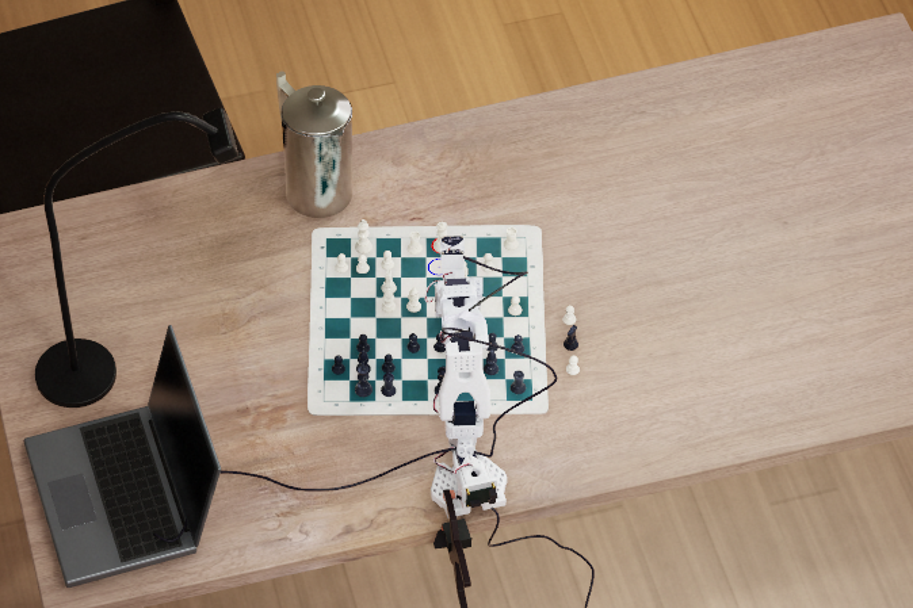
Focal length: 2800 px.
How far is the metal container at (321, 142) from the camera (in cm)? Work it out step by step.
Real span ≈ 10.4 cm
Endpoints: (283, 146), (351, 140)
Span in the image = √((351 − 283)² + (146 − 140)²) = 68 px
Depth = focal length × real span / span in the image = 2800 × 10.4 / 68 = 428.2 cm
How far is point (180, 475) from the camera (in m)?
3.959
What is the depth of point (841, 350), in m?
4.163
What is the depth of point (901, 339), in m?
4.175
